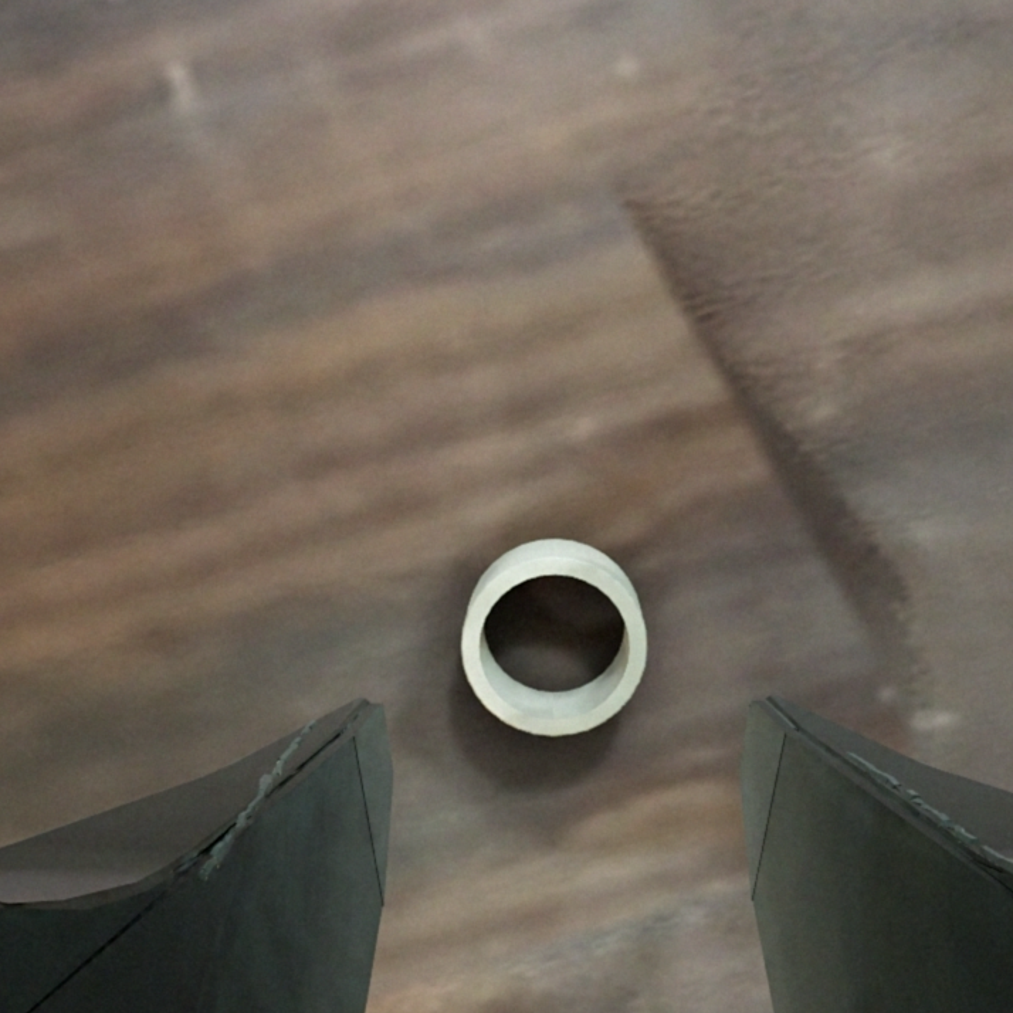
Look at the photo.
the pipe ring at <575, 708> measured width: 21 mm
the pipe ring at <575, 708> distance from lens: 158 mm
